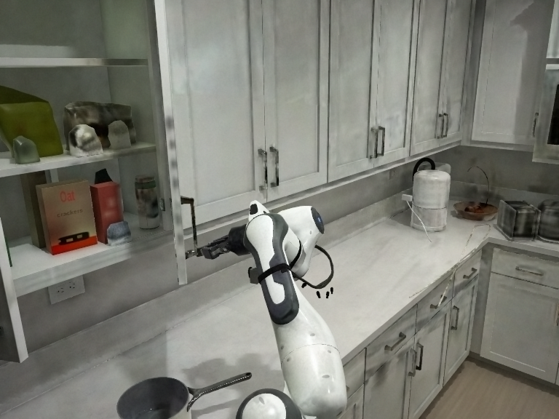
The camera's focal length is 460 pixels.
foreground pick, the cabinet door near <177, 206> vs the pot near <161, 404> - the cabinet door
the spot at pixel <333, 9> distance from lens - 6 feet
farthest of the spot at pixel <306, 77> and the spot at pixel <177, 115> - the spot at pixel <306, 77>
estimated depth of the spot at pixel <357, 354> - 6 feet
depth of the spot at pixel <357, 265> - 8 feet
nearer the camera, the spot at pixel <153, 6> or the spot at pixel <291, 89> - the spot at pixel <153, 6>
